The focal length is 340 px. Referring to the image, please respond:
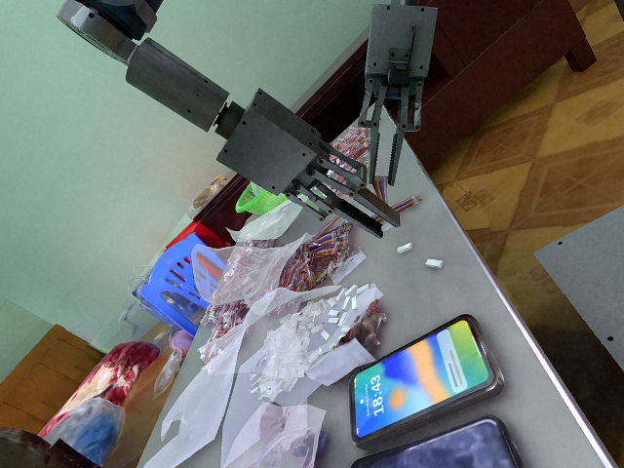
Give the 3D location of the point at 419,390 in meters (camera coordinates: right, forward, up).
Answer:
(0.094, 0.293, -0.136)

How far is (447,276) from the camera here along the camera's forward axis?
0.374 meters

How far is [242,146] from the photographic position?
35.3cm

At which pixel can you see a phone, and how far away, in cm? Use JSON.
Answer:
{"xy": [443, 383], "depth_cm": 28.1}

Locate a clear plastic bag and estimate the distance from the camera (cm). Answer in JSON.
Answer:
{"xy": [276, 217], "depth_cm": 80.1}

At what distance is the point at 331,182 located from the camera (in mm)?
381

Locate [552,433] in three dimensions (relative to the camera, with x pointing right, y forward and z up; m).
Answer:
(0.155, 0.217, -0.128)

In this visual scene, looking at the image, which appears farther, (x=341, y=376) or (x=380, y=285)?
(x=380, y=285)

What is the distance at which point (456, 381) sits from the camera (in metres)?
0.274

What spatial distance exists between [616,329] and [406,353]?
0.547m

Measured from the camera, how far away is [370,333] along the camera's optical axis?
383 millimetres

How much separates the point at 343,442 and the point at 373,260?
0.245 meters

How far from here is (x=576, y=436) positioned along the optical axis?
207 millimetres

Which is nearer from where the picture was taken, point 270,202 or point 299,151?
point 299,151

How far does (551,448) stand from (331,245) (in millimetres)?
418

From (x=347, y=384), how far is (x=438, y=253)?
0.187 metres

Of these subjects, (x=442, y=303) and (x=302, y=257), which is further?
(x=302, y=257)

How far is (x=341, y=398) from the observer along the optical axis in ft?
1.206

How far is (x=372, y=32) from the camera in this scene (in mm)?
438
